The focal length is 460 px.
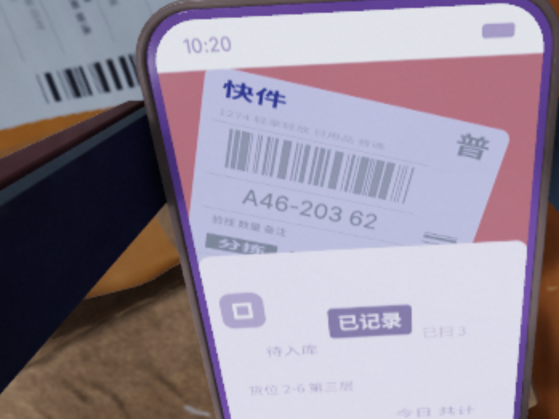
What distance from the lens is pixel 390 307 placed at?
104 millimetres

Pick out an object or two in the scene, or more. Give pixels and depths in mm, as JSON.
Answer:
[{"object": "smartphone", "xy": [290, 218], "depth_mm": 97}]

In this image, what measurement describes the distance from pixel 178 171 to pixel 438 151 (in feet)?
0.17

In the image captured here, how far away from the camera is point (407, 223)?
94mm

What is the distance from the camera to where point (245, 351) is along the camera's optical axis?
11.6 cm

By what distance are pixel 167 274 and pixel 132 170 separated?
0.15 metres

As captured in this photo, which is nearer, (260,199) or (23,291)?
(23,291)

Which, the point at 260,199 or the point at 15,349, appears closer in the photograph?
the point at 15,349

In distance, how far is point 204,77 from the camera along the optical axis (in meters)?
0.09

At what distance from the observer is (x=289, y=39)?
0.08 metres

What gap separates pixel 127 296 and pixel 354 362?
0.15 meters

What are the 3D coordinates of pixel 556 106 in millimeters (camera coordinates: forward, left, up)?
(76, -52, 19)

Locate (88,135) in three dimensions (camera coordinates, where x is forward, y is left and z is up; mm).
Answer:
(80, 29, 12)

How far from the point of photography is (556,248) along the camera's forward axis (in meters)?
0.30

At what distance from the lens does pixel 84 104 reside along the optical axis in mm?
159

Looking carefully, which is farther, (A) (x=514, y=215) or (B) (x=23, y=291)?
(A) (x=514, y=215)

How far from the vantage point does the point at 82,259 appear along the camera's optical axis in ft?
0.24
